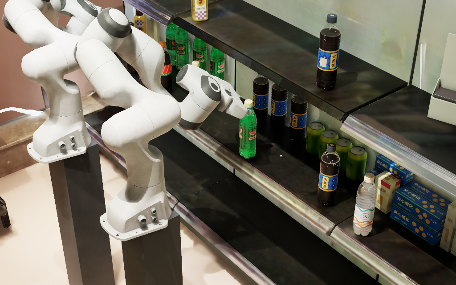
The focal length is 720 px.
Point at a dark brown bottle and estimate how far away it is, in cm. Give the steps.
Location: (327, 79)
Opposite edges: (325, 89), (332, 13)
Size in pixels = sqrt((332 - 325)**2 + (89 - 13)**2) = 76 px
True size ~ 24.1 cm
Depth = focal length * true size / size in pixels = 720 * 24.1 / 76 = 228.3 cm
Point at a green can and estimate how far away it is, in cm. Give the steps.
Location: (360, 154)
Opposite edges: (354, 180), (358, 146)
Size in pixels = sqrt((358 - 354)**2 + (180 - 146)**2) = 34 px
True size ~ 12.3 cm
Depth = focal length * true size / size in pixels = 720 * 12.3 / 34 = 260.5 cm
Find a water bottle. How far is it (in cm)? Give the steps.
Location: (364, 201)
Opposite edges: (355, 202), (375, 205)
Size in pixels = sqrt((375 - 355)**2 + (205 - 202)**2) = 20 px
True size ~ 6.1 cm
Depth = focal length * true size / size in pixels = 720 * 6.1 / 20 = 219.6 cm
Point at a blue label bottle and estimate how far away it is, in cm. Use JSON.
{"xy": [300, 117], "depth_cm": 268.7}
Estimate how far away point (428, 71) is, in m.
2.195
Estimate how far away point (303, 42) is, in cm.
250.2
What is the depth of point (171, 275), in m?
2.375
